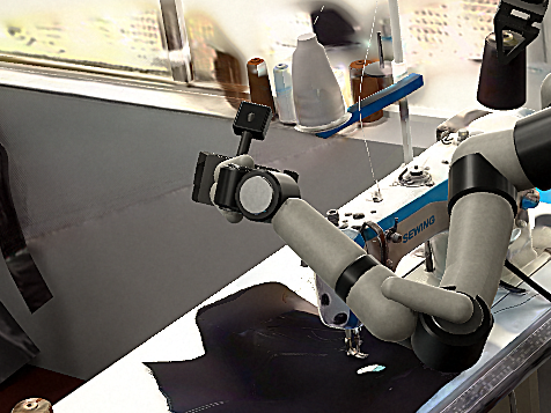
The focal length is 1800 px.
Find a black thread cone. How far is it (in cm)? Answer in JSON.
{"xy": [493, 78], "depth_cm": 264.5}
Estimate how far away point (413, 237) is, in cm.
261.1
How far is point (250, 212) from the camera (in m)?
2.184
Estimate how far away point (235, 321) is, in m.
2.777
